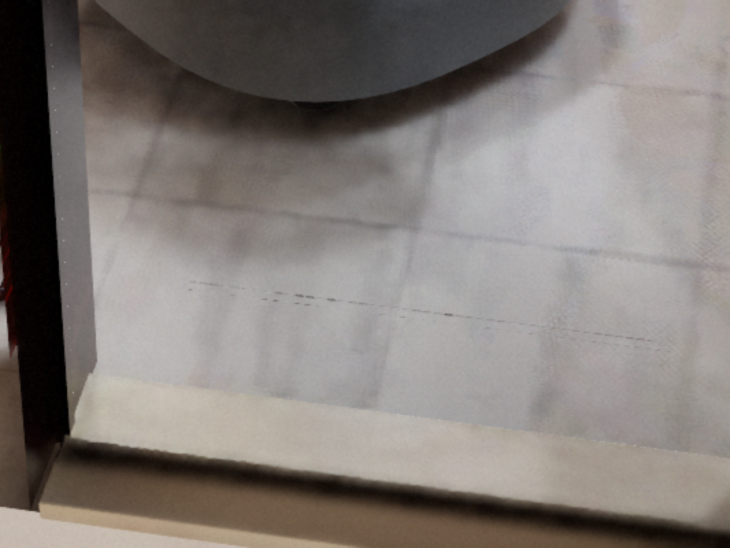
### What's the z-distance of point 669,291 from the camera?
roughly 2.73 m

### How far would I have to move to get from point 700,178 to point 615,213 in a straight line?
roughly 0.12 m

### Estimate the distance from the camera to point 722,428.
roughly 2.57 m

### What's the depth of point 615,213 in this frame?
roughly 2.83 m

### Estimate depth: point 632,36.
roughly 3.08 m

### Tell me the distance from the viewpoint to point 700,178.
roughly 2.88 m

